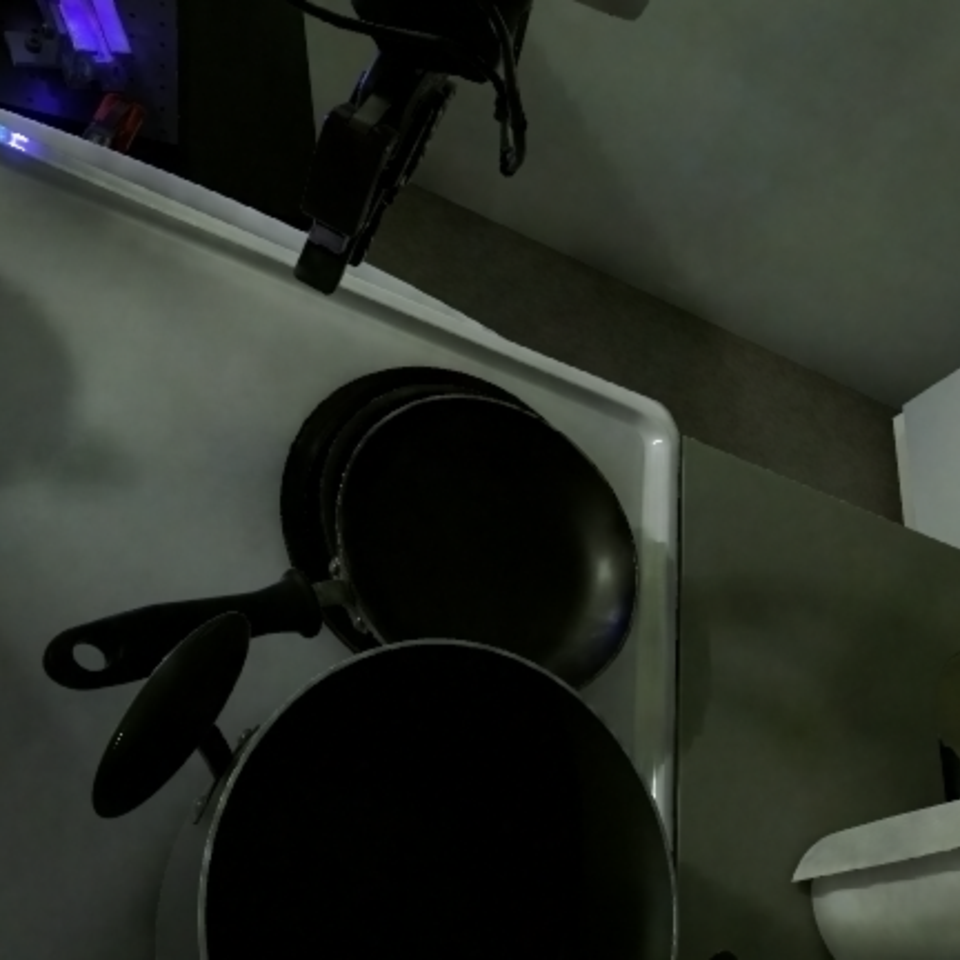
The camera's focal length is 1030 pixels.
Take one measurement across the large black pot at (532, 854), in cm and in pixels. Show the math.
Real span ≈ 26.0 cm
Edges: (93, 785), (648, 785)
Span in pixels = 648 - 93 = 555 px
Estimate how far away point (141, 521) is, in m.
0.574
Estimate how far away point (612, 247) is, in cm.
220.7
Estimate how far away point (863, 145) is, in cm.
193.6
